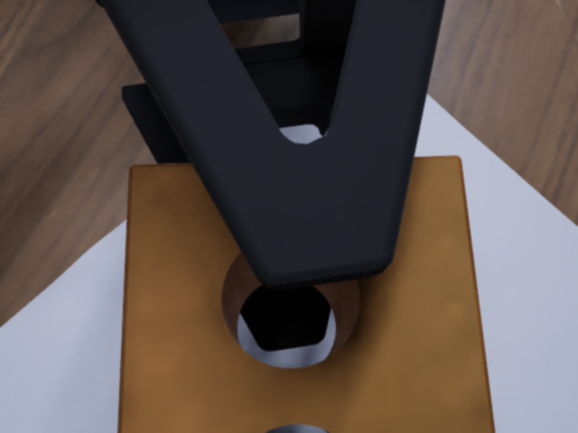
The depth of pixel (517, 41) is 244 mm.
Out of pixel (166, 81) and pixel (261, 62), closest to the camera is pixel (166, 81).
Relative to the camera, pixel (312, 48) sits at a depth of 160 mm.
